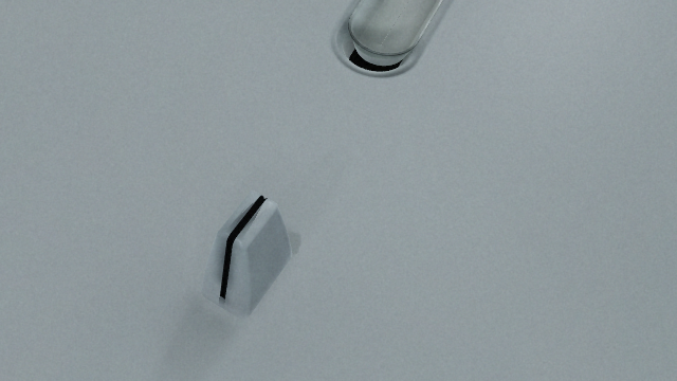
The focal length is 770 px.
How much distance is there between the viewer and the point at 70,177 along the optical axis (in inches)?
17.89

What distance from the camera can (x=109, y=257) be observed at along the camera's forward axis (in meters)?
0.429

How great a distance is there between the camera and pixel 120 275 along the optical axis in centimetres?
42.4

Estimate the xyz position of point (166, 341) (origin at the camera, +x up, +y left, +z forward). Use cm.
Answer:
(-7.9, 9.0, 40.7)

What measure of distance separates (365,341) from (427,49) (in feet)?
0.729

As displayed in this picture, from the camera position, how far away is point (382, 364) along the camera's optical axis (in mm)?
412

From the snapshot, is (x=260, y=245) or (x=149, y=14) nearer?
(x=260, y=245)

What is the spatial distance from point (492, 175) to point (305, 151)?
0.118 meters

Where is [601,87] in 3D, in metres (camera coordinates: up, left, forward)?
(0.072, -0.182, 0.536)

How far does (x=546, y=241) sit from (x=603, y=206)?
0.160 ft

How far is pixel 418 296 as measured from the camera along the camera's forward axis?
435 millimetres

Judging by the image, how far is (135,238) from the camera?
437 mm

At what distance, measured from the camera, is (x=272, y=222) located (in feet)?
1.282

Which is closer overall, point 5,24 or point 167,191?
point 167,191

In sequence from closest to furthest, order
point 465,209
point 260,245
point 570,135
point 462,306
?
point 260,245
point 462,306
point 465,209
point 570,135

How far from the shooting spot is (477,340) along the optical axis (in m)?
0.425

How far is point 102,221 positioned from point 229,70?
135mm
